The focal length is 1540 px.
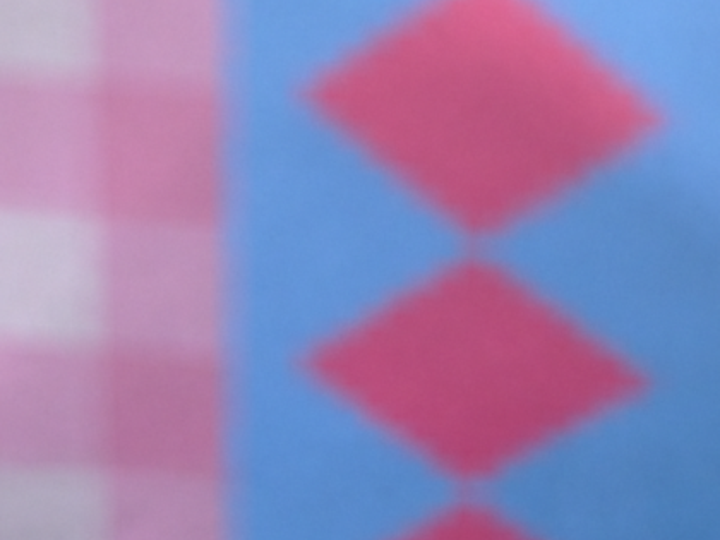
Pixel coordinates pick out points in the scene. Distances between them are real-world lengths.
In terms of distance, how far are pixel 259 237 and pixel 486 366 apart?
0.72 inches

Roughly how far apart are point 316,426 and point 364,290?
0.035 ft

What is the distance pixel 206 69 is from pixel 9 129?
14 mm

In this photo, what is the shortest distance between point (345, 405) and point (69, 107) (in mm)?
28

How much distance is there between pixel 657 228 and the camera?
0.10 m

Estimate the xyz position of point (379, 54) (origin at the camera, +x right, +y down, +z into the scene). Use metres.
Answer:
(0.001, -0.014, 0.102)

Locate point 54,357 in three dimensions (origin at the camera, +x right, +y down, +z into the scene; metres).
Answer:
(-0.022, 0.006, 0.108)

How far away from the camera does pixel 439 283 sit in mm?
106

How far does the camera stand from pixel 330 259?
0.347 ft

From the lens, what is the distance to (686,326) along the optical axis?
0.11 meters

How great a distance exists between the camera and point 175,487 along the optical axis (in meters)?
0.11

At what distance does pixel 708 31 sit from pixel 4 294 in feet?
0.17

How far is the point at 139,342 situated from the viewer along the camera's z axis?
4.24 inches

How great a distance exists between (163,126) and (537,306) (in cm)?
2.8

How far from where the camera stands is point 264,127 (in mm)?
103

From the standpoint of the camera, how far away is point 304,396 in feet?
0.36

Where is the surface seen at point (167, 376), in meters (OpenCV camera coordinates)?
(-0.014, 0.007, 0.108)

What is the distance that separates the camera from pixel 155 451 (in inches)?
4.34
